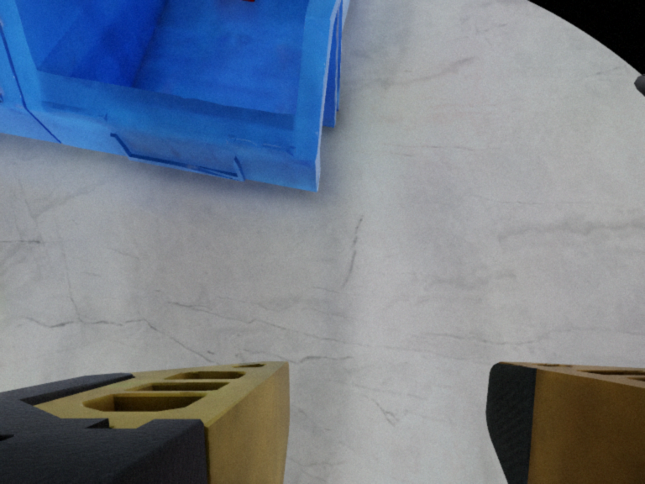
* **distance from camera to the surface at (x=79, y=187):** 290 mm.
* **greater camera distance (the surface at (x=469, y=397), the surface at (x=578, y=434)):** The surface at (x=469, y=397).
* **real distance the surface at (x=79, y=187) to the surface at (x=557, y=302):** 290 mm.
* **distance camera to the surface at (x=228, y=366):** 83 mm.
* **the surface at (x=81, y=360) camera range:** 255 mm.
